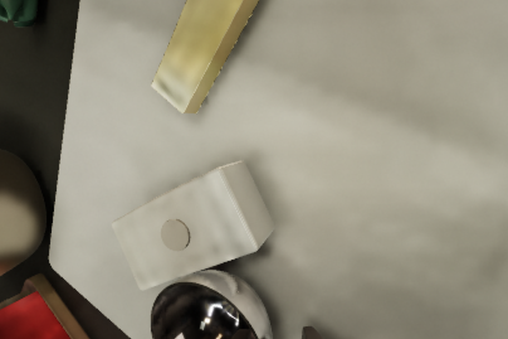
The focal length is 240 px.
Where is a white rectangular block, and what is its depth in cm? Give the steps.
Location: (196, 224)
Edge pixels: (176, 187), (211, 267)
Size in pixels = sqrt((211 - 176)^2 + (267 - 187)^2) = 87 px
Real size: about 3.8 cm
Distance = focal length * real size / size in pixels = 240 * 3.8 / 87 = 10.5 cm
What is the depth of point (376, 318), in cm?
10.5
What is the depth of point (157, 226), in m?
0.112
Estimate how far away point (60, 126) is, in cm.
18.0
